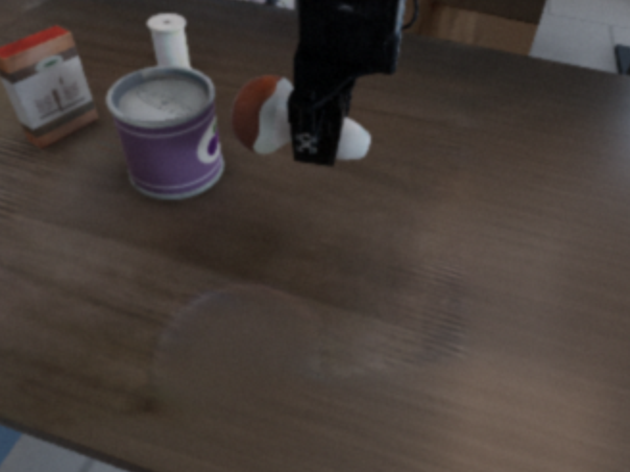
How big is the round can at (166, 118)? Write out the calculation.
Physical size ≈ 8.7 cm
Endpoints: (151, 67), (190, 195)
Size in the image = √((190 - 151)² + (195 - 67)²) = 134 px
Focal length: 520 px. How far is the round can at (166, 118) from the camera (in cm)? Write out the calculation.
Depth = focal length · physical size / size in the image = 520 · 8.7 / 134 = 33.8 cm
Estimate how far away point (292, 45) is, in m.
0.499
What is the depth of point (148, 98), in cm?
32.7
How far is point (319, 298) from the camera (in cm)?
29.4
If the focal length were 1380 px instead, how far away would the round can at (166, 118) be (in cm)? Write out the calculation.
Depth = focal length · physical size / size in the image = 1380 · 8.7 / 134 = 89.6 cm
